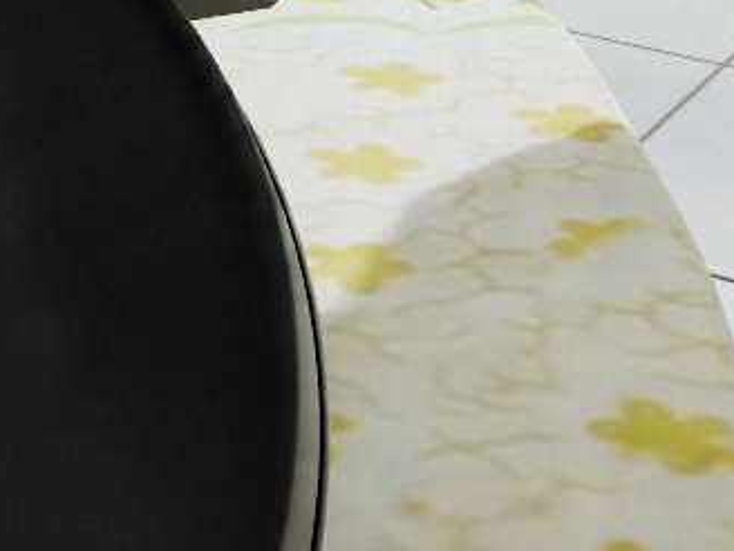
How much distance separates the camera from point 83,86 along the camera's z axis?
159mm

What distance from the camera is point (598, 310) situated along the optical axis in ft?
0.872

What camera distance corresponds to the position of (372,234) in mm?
284

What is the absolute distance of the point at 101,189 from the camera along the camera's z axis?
6.03 inches

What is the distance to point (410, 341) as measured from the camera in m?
0.257

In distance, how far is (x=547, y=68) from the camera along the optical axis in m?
0.342

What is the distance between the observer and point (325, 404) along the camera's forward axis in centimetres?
15.9

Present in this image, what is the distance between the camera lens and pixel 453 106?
327 mm
